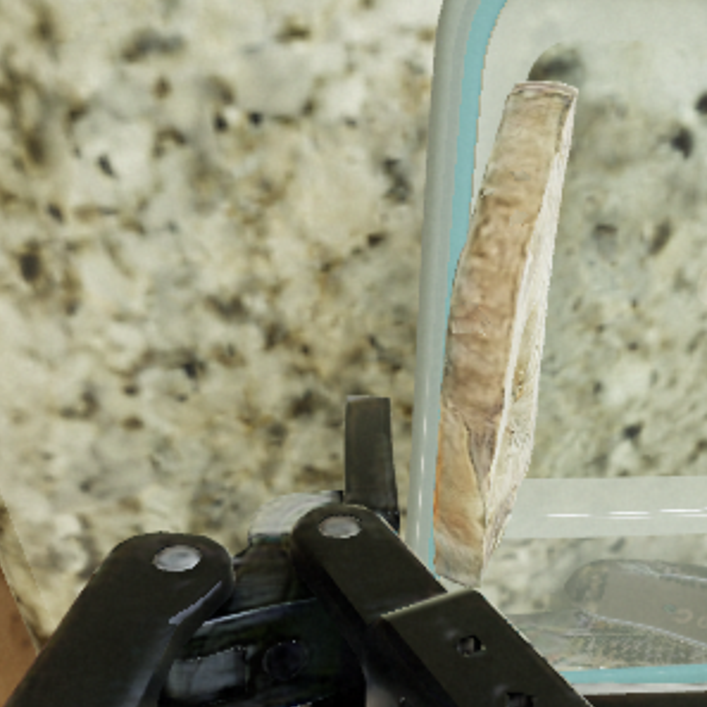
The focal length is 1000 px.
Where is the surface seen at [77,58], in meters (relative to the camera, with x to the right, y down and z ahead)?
(-0.055, -0.059, 0.219)

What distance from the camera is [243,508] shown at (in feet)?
0.86

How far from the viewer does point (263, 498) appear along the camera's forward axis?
26.1 centimetres

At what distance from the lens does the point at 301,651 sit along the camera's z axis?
0.391 ft

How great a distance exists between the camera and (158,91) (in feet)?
0.73

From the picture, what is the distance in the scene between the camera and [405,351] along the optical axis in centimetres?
24.8

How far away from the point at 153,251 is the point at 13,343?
0.04 meters

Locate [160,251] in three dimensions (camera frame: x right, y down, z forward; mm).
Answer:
(-42, -22, 235)

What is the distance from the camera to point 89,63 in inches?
8.63

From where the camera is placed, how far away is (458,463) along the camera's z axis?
0.583ft

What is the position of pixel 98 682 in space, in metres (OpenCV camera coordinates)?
(-0.023, 0.031, 0.093)

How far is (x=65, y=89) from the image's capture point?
0.22 meters

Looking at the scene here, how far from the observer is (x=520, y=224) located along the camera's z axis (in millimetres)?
177

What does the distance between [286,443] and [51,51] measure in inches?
3.98

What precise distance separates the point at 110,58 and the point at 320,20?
0.04 metres
